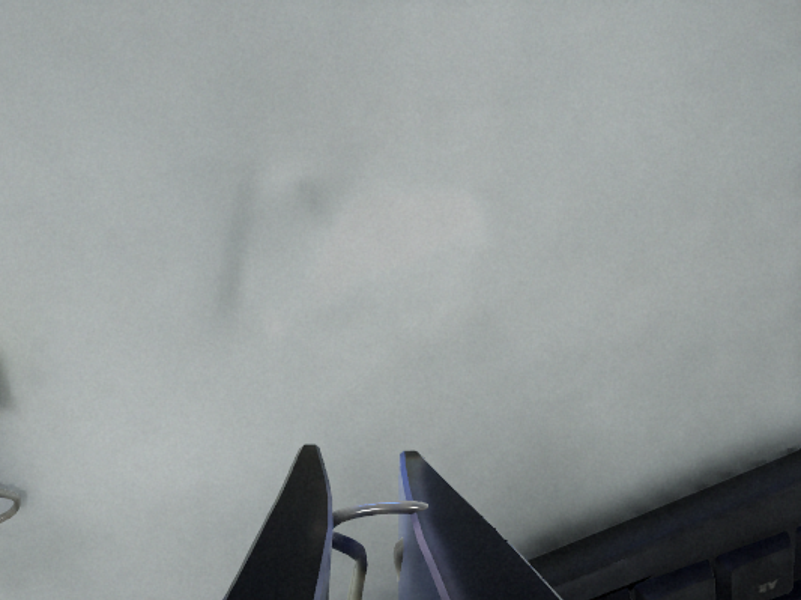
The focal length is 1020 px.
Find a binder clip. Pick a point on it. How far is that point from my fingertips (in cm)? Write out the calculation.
Where the fingertips would meet: pixel (372, 460), depth ≈ 13.4 cm
Binder clip: pixel (386, 506), depth ≈ 11.5 cm
Ahead = object depth - fingertip depth = 11.5 - 13.4 = -1.9 cm
Right of the fingertips ≈ 0.1 cm
Down from the fingertips ≈ 0.2 cm
Total distance = √(ahead² + right² + down²) = √((-1.9)² + 0.1² + 0.2²) = 1.9 cm
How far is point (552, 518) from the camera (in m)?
0.263
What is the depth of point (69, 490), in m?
0.211
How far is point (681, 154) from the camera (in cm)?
20.9
